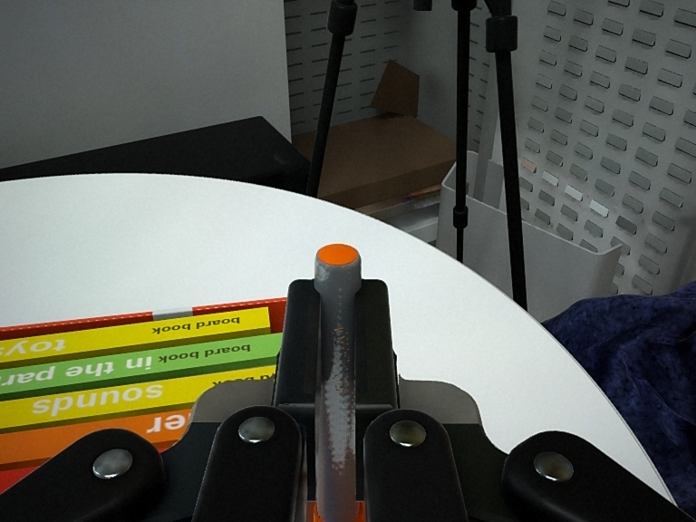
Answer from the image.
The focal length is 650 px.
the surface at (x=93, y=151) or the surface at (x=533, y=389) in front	The surface at (x=533, y=389)
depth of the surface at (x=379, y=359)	0.106m
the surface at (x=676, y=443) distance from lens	0.454m
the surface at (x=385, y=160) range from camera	1.642m
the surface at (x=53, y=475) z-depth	0.082m
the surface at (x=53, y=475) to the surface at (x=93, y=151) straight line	1.044m
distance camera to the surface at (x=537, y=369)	0.324m
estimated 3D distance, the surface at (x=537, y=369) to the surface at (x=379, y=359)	0.239m
